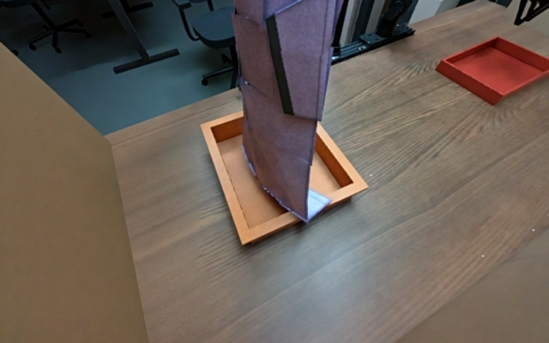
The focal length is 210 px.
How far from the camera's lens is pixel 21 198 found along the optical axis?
0.947ft

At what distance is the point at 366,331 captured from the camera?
15.08 inches

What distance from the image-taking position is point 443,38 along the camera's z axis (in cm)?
87.4

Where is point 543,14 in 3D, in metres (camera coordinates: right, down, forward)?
(1.069, -0.626, 0.843)

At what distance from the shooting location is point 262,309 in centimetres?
40.8

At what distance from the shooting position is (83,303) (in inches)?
11.85

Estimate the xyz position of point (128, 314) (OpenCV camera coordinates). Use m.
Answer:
(-0.257, 0.251, 0.373)

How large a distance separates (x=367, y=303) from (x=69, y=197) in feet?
1.90

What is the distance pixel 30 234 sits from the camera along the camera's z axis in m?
0.28

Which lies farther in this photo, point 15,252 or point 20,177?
point 20,177

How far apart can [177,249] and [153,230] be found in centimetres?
8.1

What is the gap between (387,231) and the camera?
0.47m

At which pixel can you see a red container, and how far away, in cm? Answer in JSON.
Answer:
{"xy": [500, 73], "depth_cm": 73.5}

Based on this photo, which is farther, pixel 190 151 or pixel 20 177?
pixel 190 151

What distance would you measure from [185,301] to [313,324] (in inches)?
9.88

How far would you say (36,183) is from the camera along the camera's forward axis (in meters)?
0.32

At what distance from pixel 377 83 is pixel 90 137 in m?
0.89

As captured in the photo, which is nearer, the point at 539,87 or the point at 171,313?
the point at 171,313
